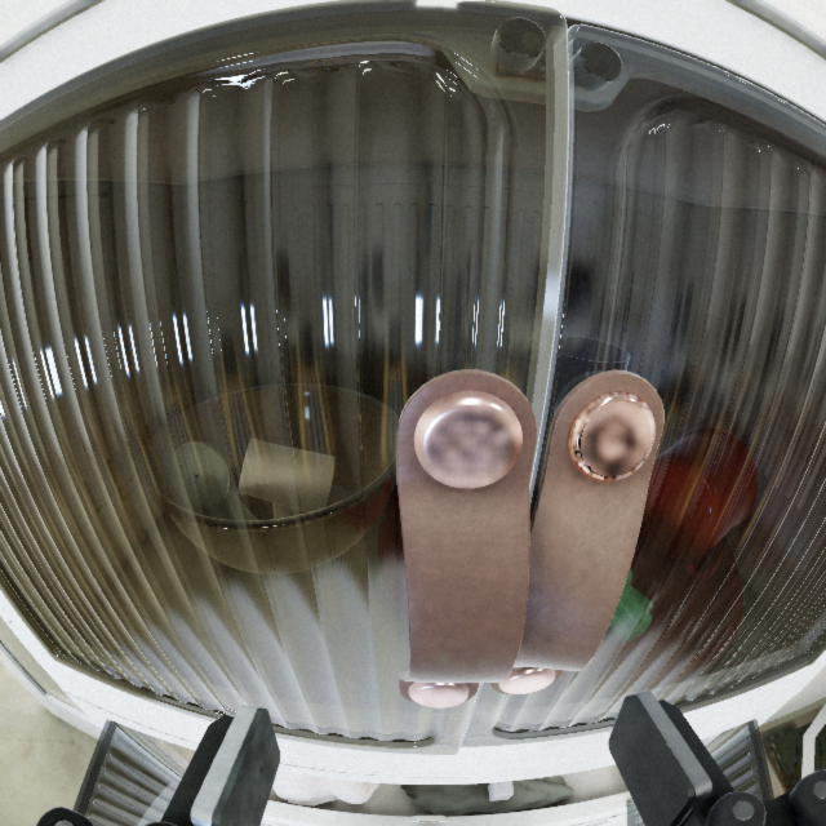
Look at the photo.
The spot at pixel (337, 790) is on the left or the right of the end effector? Left, as far as I can tell.
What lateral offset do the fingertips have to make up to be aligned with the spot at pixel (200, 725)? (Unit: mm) Probably 103 millimeters left.
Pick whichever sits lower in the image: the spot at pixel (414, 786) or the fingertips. The spot at pixel (414, 786) is lower in the image.
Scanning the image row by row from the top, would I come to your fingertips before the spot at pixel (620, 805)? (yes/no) Yes.
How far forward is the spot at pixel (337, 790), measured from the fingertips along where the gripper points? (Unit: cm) Something like 14 centimeters.
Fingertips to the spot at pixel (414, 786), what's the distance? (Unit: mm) I estimate 352 millimeters.
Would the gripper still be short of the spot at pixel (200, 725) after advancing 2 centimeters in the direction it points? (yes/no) Yes
